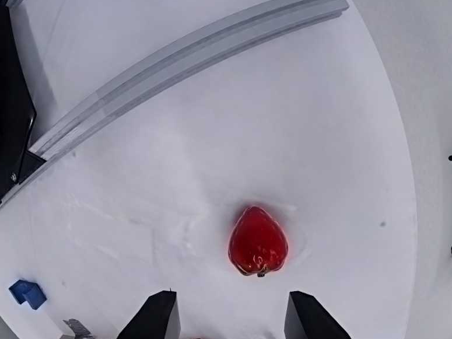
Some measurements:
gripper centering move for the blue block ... 31 centimetres to the left, 14 centimetres down
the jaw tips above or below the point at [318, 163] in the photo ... below
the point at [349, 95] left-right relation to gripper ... right
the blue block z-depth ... 18 centimetres
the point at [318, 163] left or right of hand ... right
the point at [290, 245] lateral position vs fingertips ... 5 centimetres to the right
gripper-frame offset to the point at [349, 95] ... 9 centimetres to the right, 11 centimetres up, 7 centimetres forward
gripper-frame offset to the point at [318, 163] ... 6 centimetres to the right, 6 centimetres up, 7 centimetres forward
